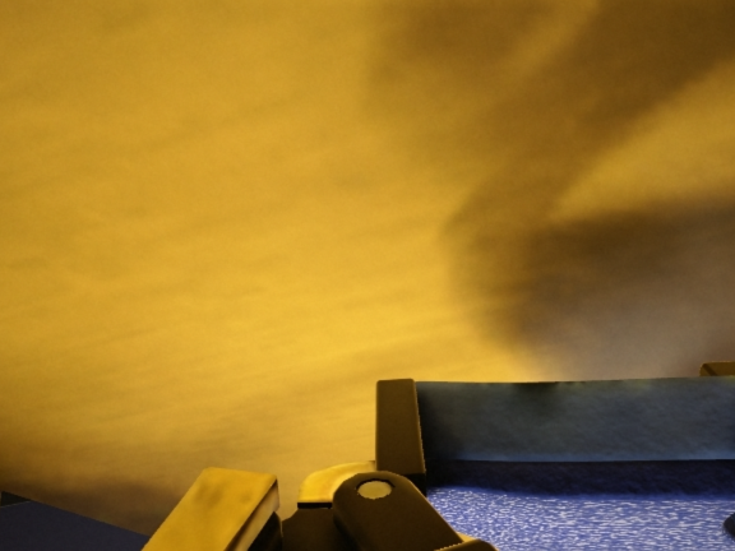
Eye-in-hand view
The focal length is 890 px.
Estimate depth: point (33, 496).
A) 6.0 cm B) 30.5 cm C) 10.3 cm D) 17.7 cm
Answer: B
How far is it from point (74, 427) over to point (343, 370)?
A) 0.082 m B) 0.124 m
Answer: A
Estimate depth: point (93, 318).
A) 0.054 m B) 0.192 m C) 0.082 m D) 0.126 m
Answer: B
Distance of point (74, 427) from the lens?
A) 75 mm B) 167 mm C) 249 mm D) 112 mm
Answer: C
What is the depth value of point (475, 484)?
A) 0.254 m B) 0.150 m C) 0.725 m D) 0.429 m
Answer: B
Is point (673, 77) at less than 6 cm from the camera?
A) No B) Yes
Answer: A
